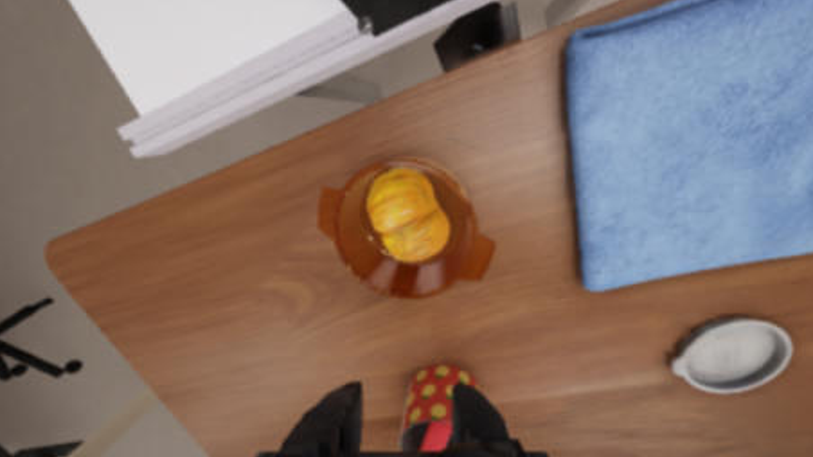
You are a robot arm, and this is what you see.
Compute the depth of the orange bowl in camera coordinates. Answer in inches. Answer: 8 inches.
Depth reading at the yellow orange squash? Answer in inches. Answer: 7 inches.
Check whether the width of the yellow orange squash is under 0.8 inches. Answer: No.
How far away does the blue folded towel sit from the point where this was shot? Answer in inches. Answer: 6 inches.
